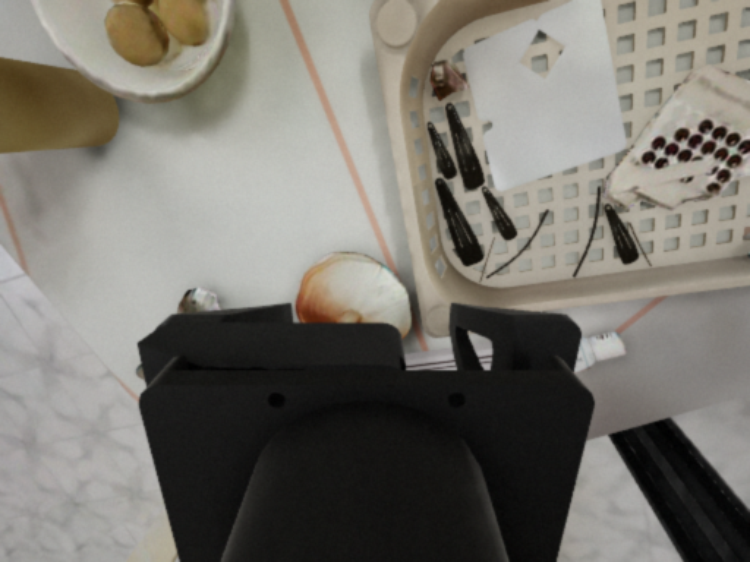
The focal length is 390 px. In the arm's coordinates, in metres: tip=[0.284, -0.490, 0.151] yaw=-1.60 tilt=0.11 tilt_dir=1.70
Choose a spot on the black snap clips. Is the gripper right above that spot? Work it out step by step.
Black snap clips: at (454, 122)
Where the gripper would land: (382, 272)
Error right in the image: about 0.039 m
Error up in the image: about 0.089 m
Image right, in the arm's axes = (cos(yaw), sin(yaw)) = (cos(-1.60), sin(-1.60)) = (-0.029, -1.000)
Image up, in the arm's axes = (-sin(yaw), cos(yaw)) = (1.000, -0.029)
Move = error right * image right + error up * image up = 0.039 * (-0.029, -1.000) + 0.089 * (1.000, -0.029) = (0.088, -0.042) m
Target = tip + move = (0.284, -0.490) + (0.088, -0.042) = (0.372, -0.532) m
Distance to move = sqrt(0.088^2 + (-0.042)^2) = 0.098 m
Lined up (within 0.02 m)? 0.098 >= 0.02, so no
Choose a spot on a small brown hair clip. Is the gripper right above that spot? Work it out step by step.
Small brown hair clip: at (454, 81)
Where the gripper would land: (382, 272)
Error right in the image: about 0.037 m
Error up in the image: about 0.108 m
Image right, in the arm's axes = (cos(yaw), sin(yaw)) = (cos(-1.60), sin(-1.60)) = (-0.029, -1.000)
Image up, in the arm's axes = (-sin(yaw), cos(yaw)) = (1.000, -0.029)
Move = error right * image right + error up * image up = 0.037 * (-0.029, -1.000) + 0.108 * (1.000, -0.029) = (0.107, -0.040) m
Target = tip + move = (0.284, -0.490) + (0.107, -0.040) = (0.391, -0.530) m
Distance to move = sqrt(0.107^2 + (-0.040)^2) = 0.114 m
Lined up (within 0.02 m)? 0.114 >= 0.02, so no
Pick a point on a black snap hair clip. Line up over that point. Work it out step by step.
Black snap hair clip: at (613, 220)
Where the gripper would land: (382, 272)
Error right in the image: about 0.135 m
Error up in the image: about 0.035 m
Image right, in the arm's axes = (cos(yaw), sin(yaw)) = (cos(-1.60), sin(-1.60)) = (-0.029, -1.000)
Image up, in the arm's axes = (-sin(yaw), cos(yaw)) = (1.000, -0.029)
Move = error right * image right + error up * image up = 0.135 * (-0.029, -1.000) + 0.035 * (1.000, -0.029) = (0.031, -0.136) m
Target = tip + move = (0.284, -0.490) + (0.031, -0.136) = (0.315, -0.626) m
Distance to move = sqrt(0.031^2 + (-0.136)^2) = 0.139 m
Lined up before moving (within 0.02 m)? 0.139 >= 0.02, so no
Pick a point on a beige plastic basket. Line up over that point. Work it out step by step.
Beige plastic basket: at (552, 287)
Where the gripper would land: (382, 272)
Error right in the image: about 0.107 m
Error up in the image: about -0.009 m
Image right, in the arm's axes = (cos(yaw), sin(yaw)) = (cos(-1.60), sin(-1.60)) = (-0.029, -1.000)
Image up, in the arm's axes = (-sin(yaw), cos(yaw)) = (1.000, -0.029)
Move = error right * image right + error up * image up = 0.107 * (-0.029, -1.000) + (-0.009) * (1.000, -0.029) = (-0.012, -0.107) m
Target = tip + move = (0.284, -0.490) + (-0.012, -0.107) = (0.272, -0.597) m
Distance to move = sqrt((-0.012)^2 + (-0.107)^2) = 0.108 m
Lined up before moving (within 0.02 m)? 0.108 >= 0.02, so no
